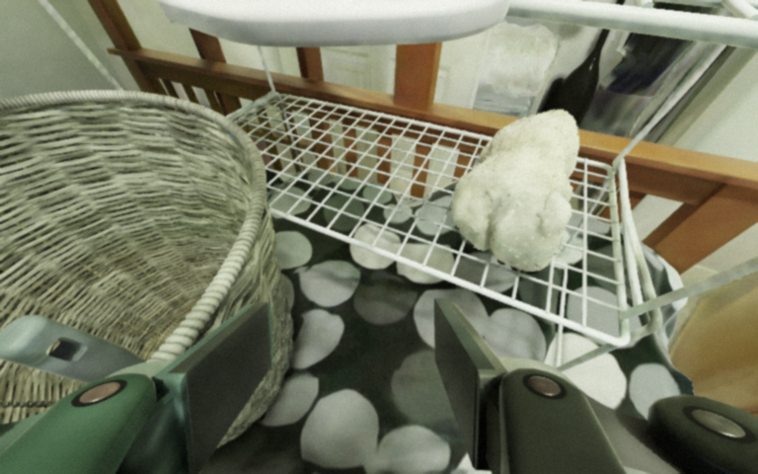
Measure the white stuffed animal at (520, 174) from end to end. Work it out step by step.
Actual size ~ 14.2 cm
Opposite edges: (496, 257), (539, 113)
Size in the image = sqrt((539 - 496)**2 + (257 - 113)**2) = 150 px
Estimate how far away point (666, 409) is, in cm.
3.6
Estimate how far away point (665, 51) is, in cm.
111.9
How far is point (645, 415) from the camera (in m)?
0.300
